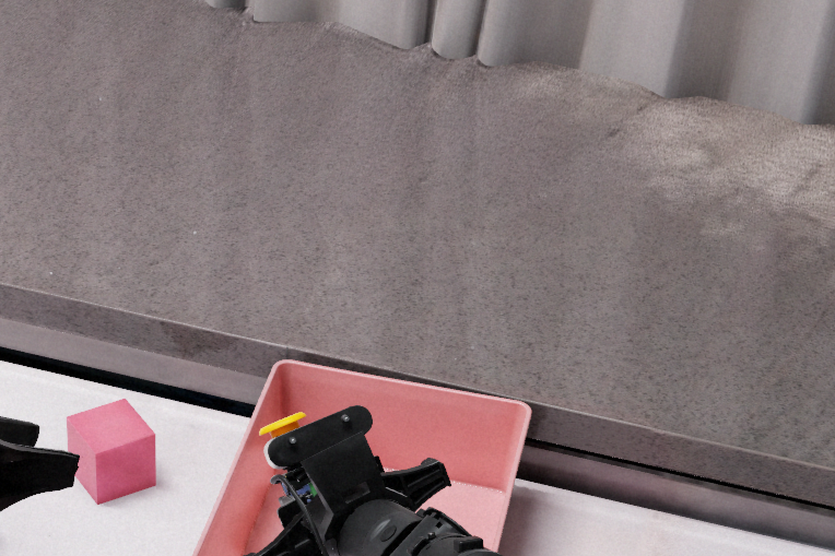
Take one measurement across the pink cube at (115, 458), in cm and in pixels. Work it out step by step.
True span ≈ 8.3 cm
Opposite edges: (99, 406), (127, 494)
Span in the image = √((127 - 99)² + (494 - 406)²) = 92 px
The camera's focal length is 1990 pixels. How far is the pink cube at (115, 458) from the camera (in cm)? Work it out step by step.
Distance from the camera = focal length × true span / span in the image = 1990 × 8.3 / 92 = 179.5 cm
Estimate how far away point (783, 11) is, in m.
2.18
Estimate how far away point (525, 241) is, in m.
1.99
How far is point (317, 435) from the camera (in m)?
1.36
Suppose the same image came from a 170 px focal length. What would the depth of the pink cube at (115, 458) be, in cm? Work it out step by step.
Distance from the camera = focal length × true span / span in the image = 170 × 8.3 / 92 = 15.3 cm
